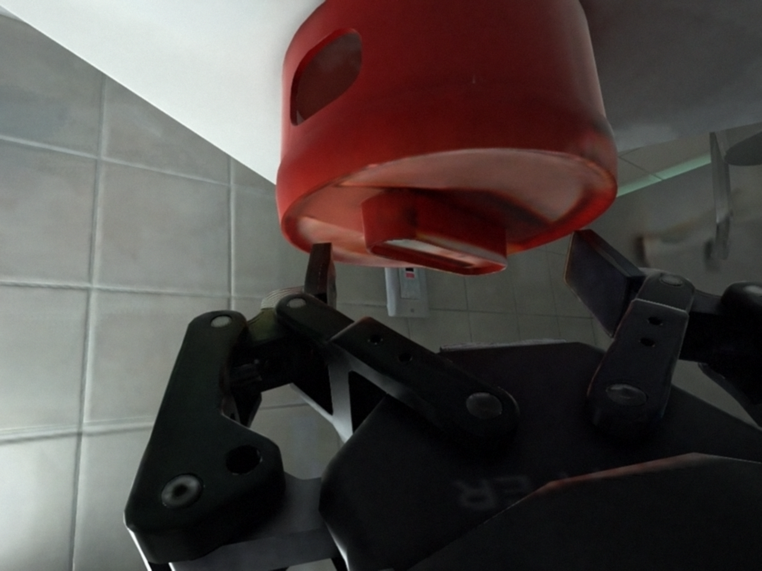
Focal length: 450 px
[request] How far left/right must the TCP travel to sit in line with the spot at (621,6), in millimeters?
[reply] right: 56
[request] Could you work out how far sideways the hand has to go to line up with the spot at (609,56), in millimeters?
[reply] right: 65
[request] lateral delta fingertips to the spot at (49,226)
I need it in millimeters.
[reply] left: 273
